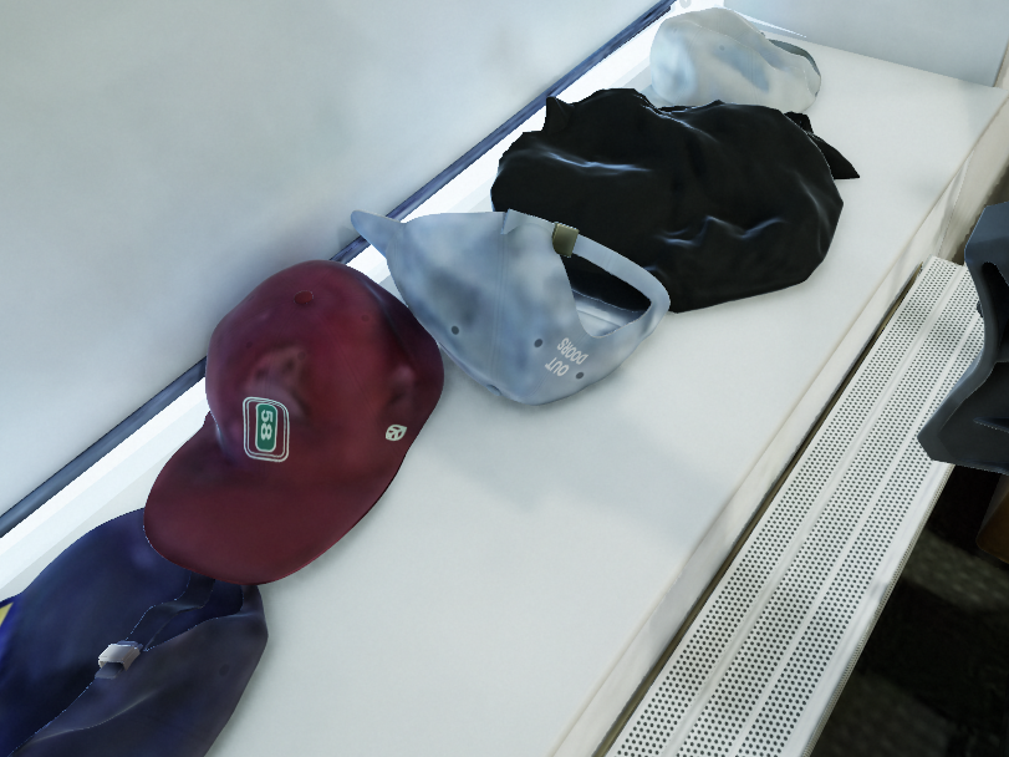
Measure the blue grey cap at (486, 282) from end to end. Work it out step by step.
True size ≈ 24.4 cm
Edge pixels: (364, 210), (621, 362)
Size in the image = sqrt((621 - 364)^2 + (362 - 210)^2) = 299 px
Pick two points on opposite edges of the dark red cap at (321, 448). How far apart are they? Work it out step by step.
True size ≈ 15.9 cm
Edge pixels: (205, 382), (388, 486)
Size in the image = sqrt((388 - 205)^2 + (486 - 382)^2) = 210 px
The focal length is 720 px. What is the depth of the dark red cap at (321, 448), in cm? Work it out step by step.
Depth = focal length * true size / size in the image = 720 * 15.9 / 210 = 54.5 cm
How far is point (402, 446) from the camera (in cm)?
55.9
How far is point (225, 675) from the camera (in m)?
0.44
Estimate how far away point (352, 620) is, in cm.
47.4
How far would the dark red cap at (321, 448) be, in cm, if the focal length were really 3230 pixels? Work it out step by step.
Depth = focal length * true size / size in the image = 3230 * 15.9 / 210 = 244.6 cm
